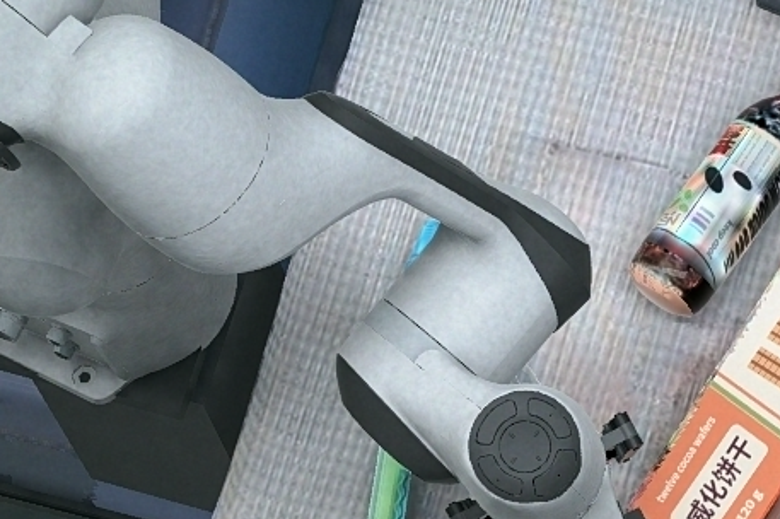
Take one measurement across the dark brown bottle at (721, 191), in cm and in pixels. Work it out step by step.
Physical size ≈ 6.1 cm
Opposite edges: (694, 172), (766, 223)
Apparent size = √((766 − 694)² + (223 − 172)²) = 88 px
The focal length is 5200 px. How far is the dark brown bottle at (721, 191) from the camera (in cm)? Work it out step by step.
Depth = focal length × physical size ÷ apparent size = 5200 × 6.1 ÷ 88 = 360.5 cm
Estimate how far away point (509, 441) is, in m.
3.169
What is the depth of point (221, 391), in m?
3.702
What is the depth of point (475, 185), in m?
3.170
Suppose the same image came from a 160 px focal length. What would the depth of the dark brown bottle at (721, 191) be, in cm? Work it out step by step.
Depth = focal length × physical size ÷ apparent size = 160 × 6.1 ÷ 88 = 11.1 cm
